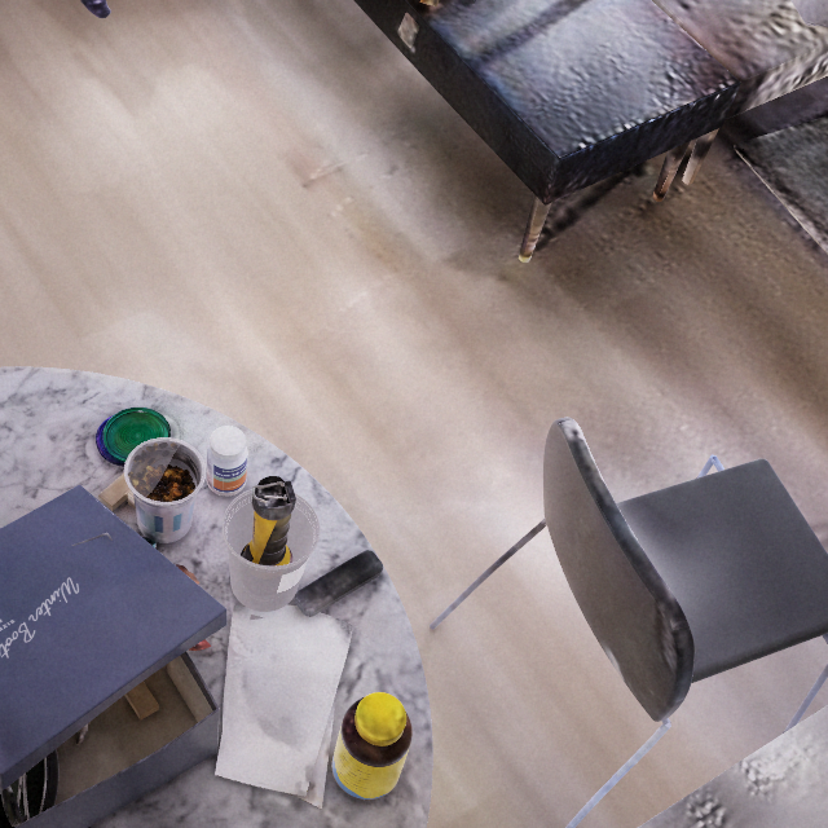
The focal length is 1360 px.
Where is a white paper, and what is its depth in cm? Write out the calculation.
Location: (289, 664)
Edges: (251, 785), (296, 606)
Size in the image = sqrt((296 - 251)^2 + (785 - 606)^2) = 185 px
Physical size: about 23.8 cm
Depth = focal length * physical size / size in the image = 1360 * 23.8 / 185 = 175.0 cm
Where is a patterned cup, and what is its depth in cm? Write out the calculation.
Location: (152, 523)
Edges: (137, 517), (192, 519)
Size in the image = sqrt((192 - 137)^2 + (519 - 517)^2) = 55 px
Physical size: about 7.0 cm
Depth = focal length * physical size / size in the image = 1360 * 7.0 / 55 = 173.1 cm
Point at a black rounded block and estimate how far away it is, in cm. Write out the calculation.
Location: (364, 566)
Edges: (299, 607), (378, 558)
Size in the image = sqrt((378 - 299)^2 + (607 - 558)^2) = 93 px
Physical size: about 12.6 cm
Depth = focal length * physical size / size in the image = 1360 * 12.6 / 93 = 184.3 cm
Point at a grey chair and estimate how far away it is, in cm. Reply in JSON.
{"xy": [673, 624], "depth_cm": 178.1}
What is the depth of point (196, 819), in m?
1.57
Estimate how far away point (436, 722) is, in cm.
247.9
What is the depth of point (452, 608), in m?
2.52
